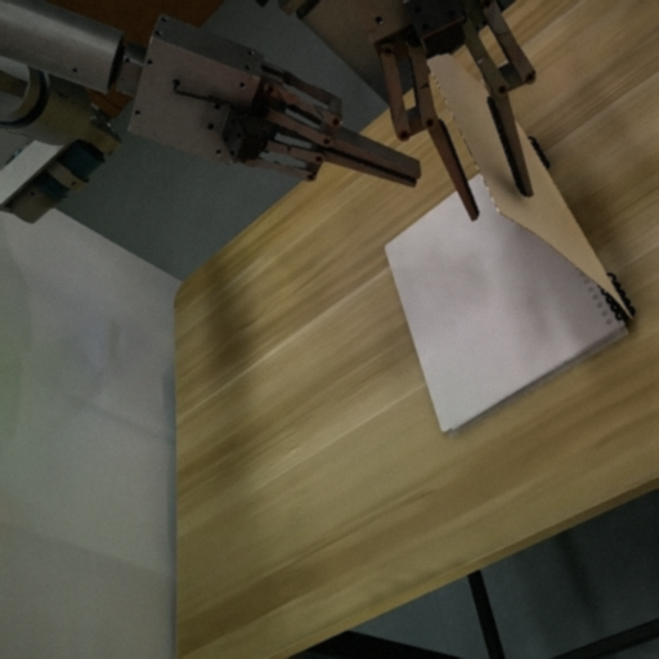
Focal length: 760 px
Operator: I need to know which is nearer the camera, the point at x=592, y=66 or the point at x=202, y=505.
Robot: the point at x=592, y=66
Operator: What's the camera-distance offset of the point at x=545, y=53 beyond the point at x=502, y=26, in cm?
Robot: 36 cm
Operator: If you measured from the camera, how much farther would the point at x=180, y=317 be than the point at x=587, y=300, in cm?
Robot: 48 cm
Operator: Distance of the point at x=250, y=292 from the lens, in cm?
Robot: 103 cm
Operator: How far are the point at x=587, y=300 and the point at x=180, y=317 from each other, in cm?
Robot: 66 cm
